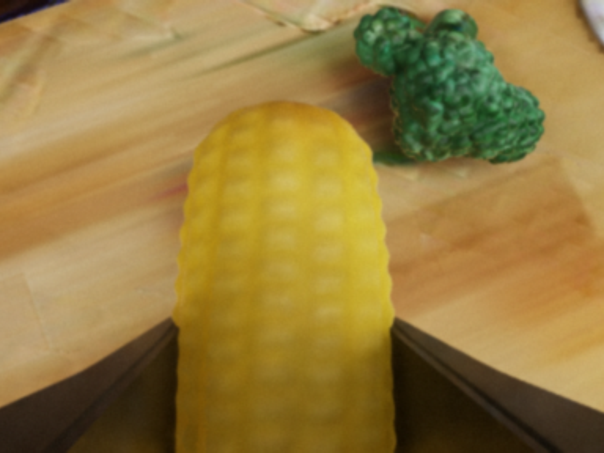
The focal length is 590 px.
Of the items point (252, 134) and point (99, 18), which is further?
point (99, 18)

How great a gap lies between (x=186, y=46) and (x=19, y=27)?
0.175 feet

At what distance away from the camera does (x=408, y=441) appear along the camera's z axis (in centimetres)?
8.3

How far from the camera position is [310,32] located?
0.650 ft

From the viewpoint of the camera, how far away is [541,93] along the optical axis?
0.672ft

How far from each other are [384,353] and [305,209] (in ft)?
0.081

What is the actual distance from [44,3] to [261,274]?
5.87 inches

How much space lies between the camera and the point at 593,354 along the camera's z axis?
0.191 meters

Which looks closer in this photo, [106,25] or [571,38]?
[106,25]

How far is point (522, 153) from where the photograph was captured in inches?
7.17

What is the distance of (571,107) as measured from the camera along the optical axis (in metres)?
0.205

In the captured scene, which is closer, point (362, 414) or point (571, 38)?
point (362, 414)

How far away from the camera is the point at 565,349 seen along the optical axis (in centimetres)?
19.0

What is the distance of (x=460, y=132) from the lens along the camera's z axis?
16.8 centimetres

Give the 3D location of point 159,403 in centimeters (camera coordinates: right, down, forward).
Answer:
(-1.9, 2.3, 7.7)

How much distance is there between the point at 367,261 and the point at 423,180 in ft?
0.362

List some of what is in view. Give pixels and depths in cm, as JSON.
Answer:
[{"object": "green broccoli", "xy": [504, 126], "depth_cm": 16.7}, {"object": "yellow corn", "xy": [271, 250], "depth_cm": 8.5}]

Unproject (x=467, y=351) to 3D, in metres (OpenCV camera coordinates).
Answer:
(0.051, 0.038, 0.186)
